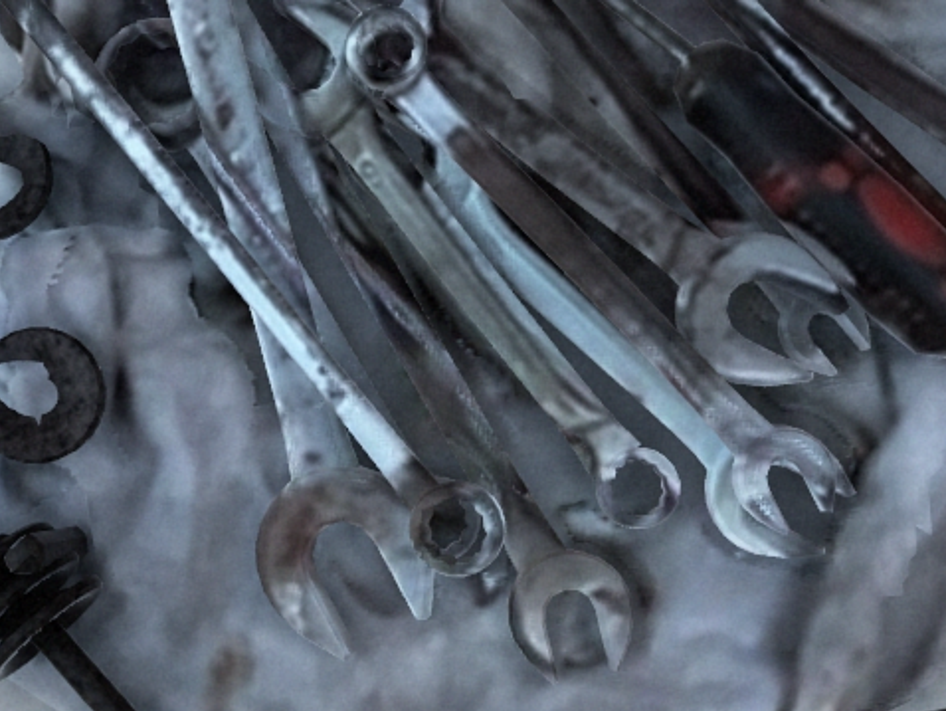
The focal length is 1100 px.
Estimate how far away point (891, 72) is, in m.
0.252
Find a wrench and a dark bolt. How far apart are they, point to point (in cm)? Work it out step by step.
Wrench: pixel (509, 333), depth ≈ 24.8 cm
Dark bolt: pixel (36, 563), depth ≈ 22.6 cm
Difference across the image ≈ 11.2 cm
Depth difference = 24.8 - 22.6 = 2.2 cm
Total distance = sqrt(difference across the image^2 + depth difference^2) = sqrt(11.2^2 + 2.2^2) = 11.4 cm
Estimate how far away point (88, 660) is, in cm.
23.9
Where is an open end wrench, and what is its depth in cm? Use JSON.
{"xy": [497, 111], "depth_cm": 25.6}
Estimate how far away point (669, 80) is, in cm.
25.8
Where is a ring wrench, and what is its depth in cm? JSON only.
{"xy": [127, 44], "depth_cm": 25.9}
